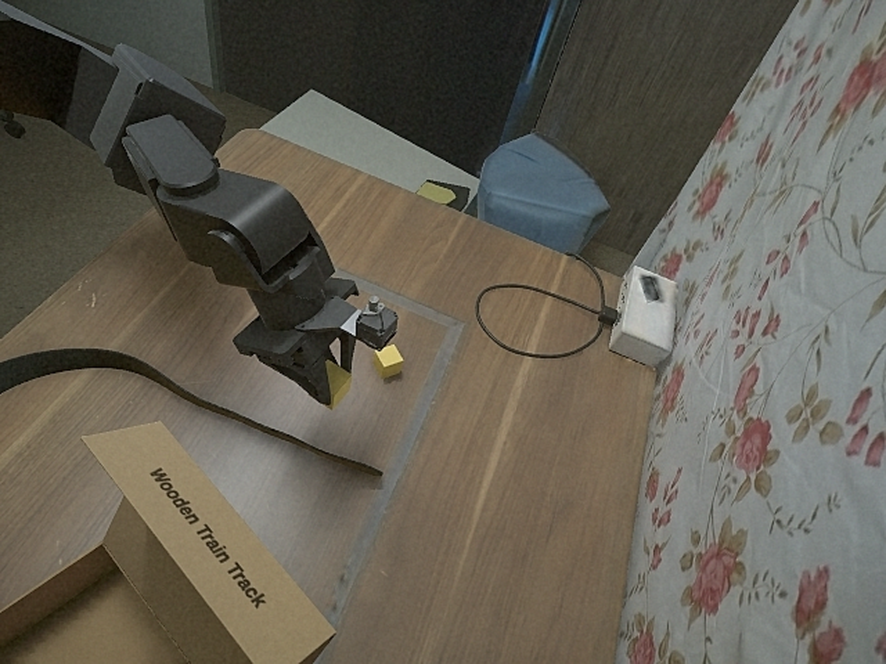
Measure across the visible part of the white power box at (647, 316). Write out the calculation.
Physical span ~ 7.6 cm
Opposite edges: (619, 311), (675, 322)
Apparent span = sqrt((675 - 619)**2 + (322 - 311)**2) = 57 px
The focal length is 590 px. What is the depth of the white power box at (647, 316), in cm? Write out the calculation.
Distance = focal length * physical span / apparent span = 590 * 7.6 / 57 = 78.7 cm
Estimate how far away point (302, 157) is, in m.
0.944
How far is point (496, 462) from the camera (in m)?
0.684
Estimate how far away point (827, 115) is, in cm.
57.2
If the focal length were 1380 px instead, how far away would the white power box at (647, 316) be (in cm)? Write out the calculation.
Distance = focal length * physical span / apparent span = 1380 * 7.6 / 57 = 184.0 cm
